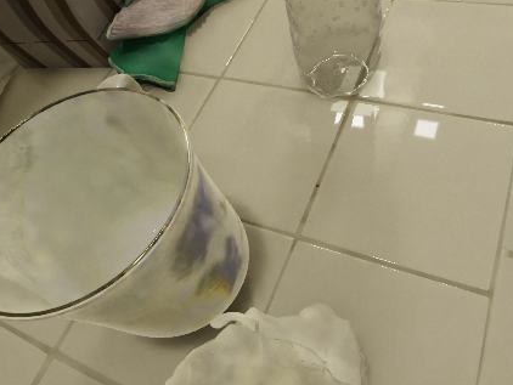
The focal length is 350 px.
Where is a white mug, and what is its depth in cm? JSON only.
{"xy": [107, 201], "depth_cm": 18.6}
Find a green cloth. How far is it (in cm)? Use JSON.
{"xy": [140, 54], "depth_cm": 29.5}
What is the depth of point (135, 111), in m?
0.14
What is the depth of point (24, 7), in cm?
27.3
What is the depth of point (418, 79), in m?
0.25
